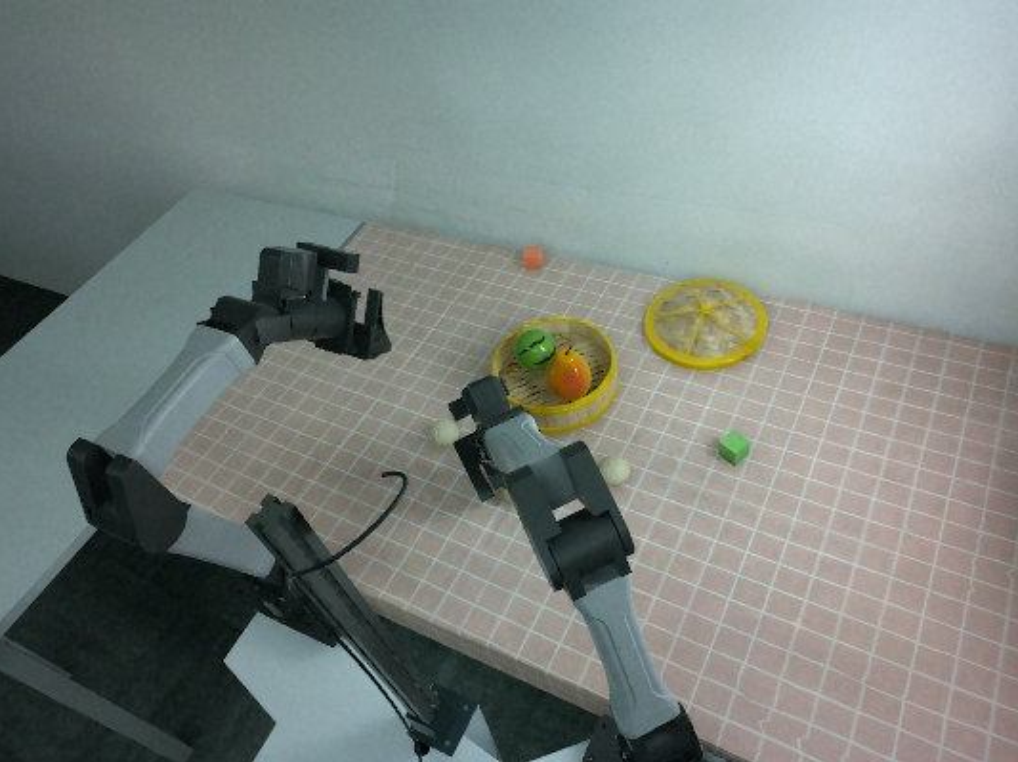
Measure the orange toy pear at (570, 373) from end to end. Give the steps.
Actual size: about 8.1 cm
Opposite edges: (551, 393), (584, 360)
Apparent size = sqrt((584 - 551)^2 + (393 - 360)^2) = 47 px
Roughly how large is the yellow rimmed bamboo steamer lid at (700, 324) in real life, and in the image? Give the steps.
Actual size: about 21.7 cm
Opposite edges: (645, 324), (767, 324)
Apparent size = 767 - 645 = 122 px
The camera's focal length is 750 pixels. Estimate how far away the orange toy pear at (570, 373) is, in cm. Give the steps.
Distance from the camera = focal length * actual size / apparent size = 750 * 8.1 / 47 = 129.3 cm
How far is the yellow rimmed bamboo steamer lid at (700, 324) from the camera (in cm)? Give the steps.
Distance from the camera = focal length * actual size / apparent size = 750 * 21.7 / 122 = 133.4 cm
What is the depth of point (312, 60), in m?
1.499
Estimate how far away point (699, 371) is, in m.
1.331
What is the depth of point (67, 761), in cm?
182.1
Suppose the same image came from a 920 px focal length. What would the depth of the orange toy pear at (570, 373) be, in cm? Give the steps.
Distance from the camera = focal length * actual size / apparent size = 920 * 8.1 / 47 = 158.6 cm
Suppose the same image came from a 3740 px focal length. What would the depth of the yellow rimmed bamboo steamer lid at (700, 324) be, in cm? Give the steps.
Distance from the camera = focal length * actual size / apparent size = 3740 * 21.7 / 122 = 665.2 cm
